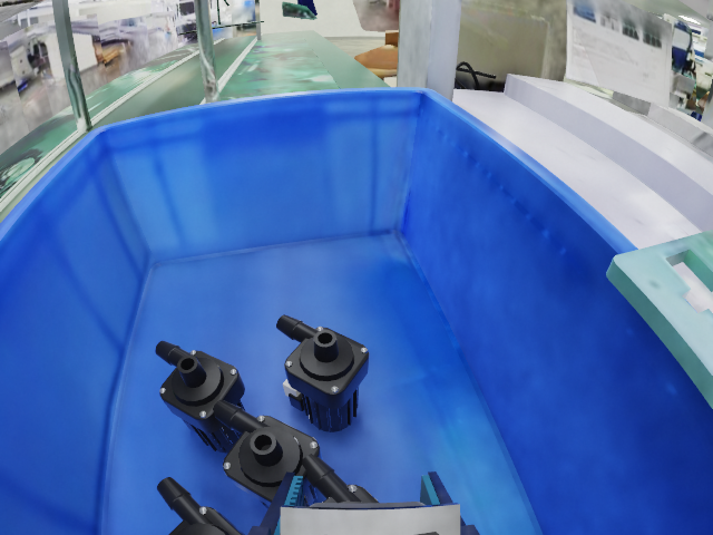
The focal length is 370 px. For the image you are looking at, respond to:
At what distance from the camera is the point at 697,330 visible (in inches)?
3.57

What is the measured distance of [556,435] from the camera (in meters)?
0.175

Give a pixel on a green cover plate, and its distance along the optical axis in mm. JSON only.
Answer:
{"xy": [663, 300], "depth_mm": 103}

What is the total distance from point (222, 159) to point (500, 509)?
0.372 meters

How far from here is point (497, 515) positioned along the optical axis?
0.188 metres

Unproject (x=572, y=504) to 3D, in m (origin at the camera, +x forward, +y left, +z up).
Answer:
(0.153, -0.120, -0.132)

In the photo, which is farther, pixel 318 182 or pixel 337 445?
pixel 318 182

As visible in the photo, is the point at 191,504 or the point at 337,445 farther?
the point at 337,445

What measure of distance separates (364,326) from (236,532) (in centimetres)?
20.6

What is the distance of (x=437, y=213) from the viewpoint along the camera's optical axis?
0.327 metres

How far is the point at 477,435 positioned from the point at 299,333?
0.144 metres

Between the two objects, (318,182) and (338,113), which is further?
(318,182)

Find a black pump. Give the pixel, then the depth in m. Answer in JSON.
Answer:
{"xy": [325, 378], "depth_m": 0.194}

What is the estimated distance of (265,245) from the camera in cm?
39.6

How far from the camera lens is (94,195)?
10.46 inches

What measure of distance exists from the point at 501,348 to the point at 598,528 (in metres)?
0.135

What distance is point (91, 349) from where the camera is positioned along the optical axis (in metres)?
0.226

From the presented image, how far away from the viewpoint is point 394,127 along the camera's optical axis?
357mm

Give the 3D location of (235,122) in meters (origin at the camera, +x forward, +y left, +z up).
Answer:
(0.319, 0.114, 0.137)
